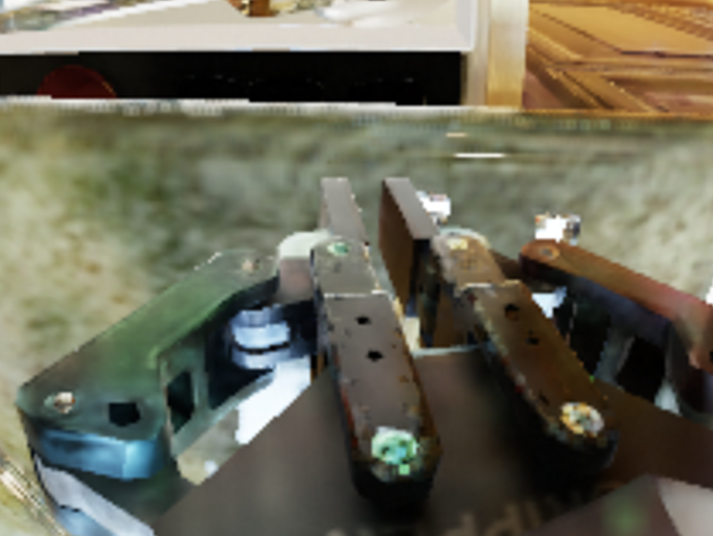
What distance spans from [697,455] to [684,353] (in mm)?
23

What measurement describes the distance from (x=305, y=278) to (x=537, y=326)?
49 mm

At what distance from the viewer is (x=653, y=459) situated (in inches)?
3.25

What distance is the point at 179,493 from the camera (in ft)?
0.27

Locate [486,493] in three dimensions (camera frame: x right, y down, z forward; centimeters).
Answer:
(1.7, 3.0, 7.9)

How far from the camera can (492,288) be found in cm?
10.9

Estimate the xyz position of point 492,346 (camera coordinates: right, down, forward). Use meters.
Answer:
(0.021, 0.013, 0.097)

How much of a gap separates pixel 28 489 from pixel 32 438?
261mm

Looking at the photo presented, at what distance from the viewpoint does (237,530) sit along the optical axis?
0.239 ft

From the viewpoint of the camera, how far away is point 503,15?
25.8 cm

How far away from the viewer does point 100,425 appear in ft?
0.26

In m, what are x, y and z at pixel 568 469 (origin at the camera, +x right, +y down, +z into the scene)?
(0.028, 0.027, 0.078)

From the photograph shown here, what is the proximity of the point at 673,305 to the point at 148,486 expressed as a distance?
0.09 metres

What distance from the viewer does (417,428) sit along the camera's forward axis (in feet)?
0.26

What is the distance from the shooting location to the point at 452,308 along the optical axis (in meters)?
0.12

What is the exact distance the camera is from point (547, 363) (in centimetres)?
9.2
